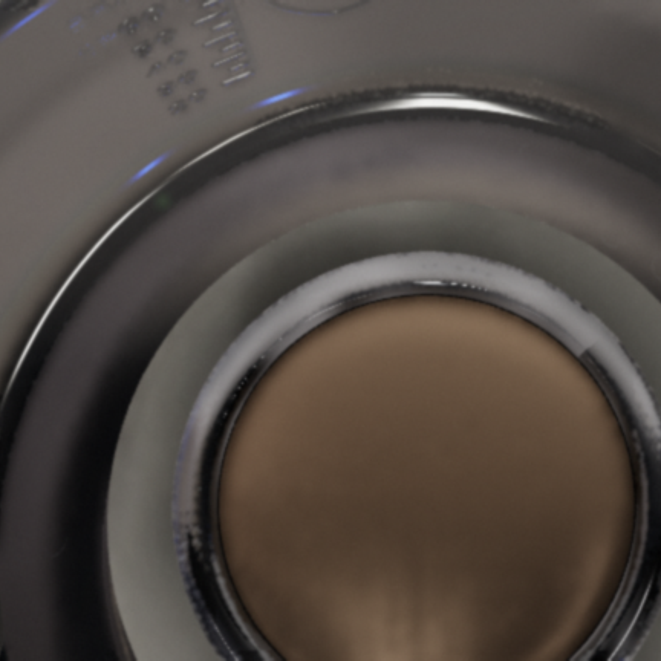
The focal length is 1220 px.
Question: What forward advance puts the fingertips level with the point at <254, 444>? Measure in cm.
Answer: 1.0 centimeters

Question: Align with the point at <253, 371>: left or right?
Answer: left

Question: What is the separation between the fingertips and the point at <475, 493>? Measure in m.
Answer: 0.010 meters

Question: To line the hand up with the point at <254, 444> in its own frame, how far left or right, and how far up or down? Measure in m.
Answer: 0.017 meters to the left / 0.011 meters up

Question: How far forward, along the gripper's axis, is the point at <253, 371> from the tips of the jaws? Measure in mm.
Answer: 13 millimeters

